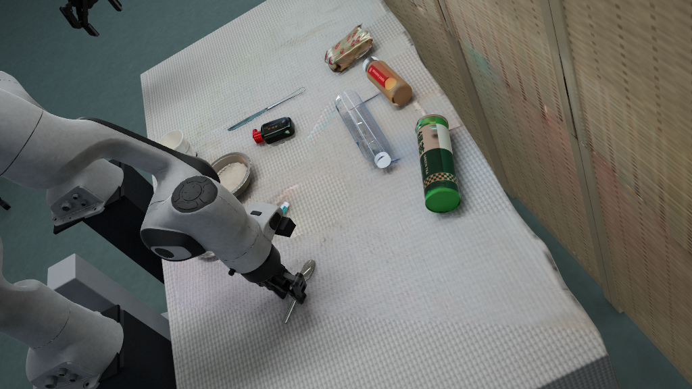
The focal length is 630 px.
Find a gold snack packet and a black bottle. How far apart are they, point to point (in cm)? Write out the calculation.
Gold snack packet: pixel (355, 41), depth ≈ 153.4 cm
Black bottle: pixel (281, 129), depth ≈ 146.4 cm
Difference across the image ≈ 28.0 cm
Depth difference = 153.4 - 146.4 = 7.0 cm
Total distance = sqrt(difference across the image^2 + depth difference^2) = sqrt(28.0^2 + 7.0^2) = 28.9 cm
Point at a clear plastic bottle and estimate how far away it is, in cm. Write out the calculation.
Location: (357, 119)
Edge pixels: (350, 132), (372, 117)
Apparent size = sqrt((372 - 350)^2 + (132 - 117)^2) = 27 px
Physical size ≈ 5.7 cm
Depth = focal length * physical size / apparent size = 630 * 5.7 / 27 = 133.0 cm
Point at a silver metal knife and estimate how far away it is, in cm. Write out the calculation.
Location: (248, 119)
Edge pixels: (228, 131), (304, 88)
Apparent size = sqrt((304 - 228)^2 + (131 - 88)^2) = 87 px
Physical size ≈ 22.1 cm
Depth = focal length * physical size / apparent size = 630 * 22.1 / 87 = 160.0 cm
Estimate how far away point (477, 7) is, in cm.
127.0
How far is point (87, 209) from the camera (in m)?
1.630
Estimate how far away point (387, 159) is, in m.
1.274
